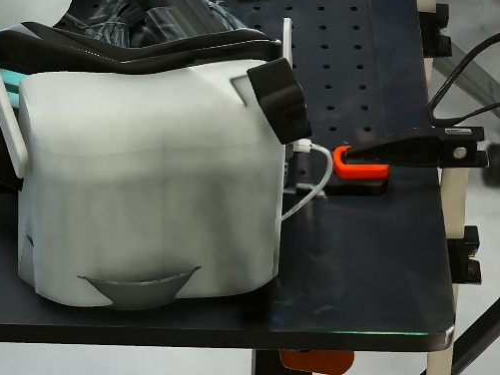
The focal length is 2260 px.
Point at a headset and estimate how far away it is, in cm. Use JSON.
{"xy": [145, 162], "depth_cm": 142.9}
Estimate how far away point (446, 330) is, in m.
1.50
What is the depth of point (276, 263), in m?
1.51
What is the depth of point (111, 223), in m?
1.45
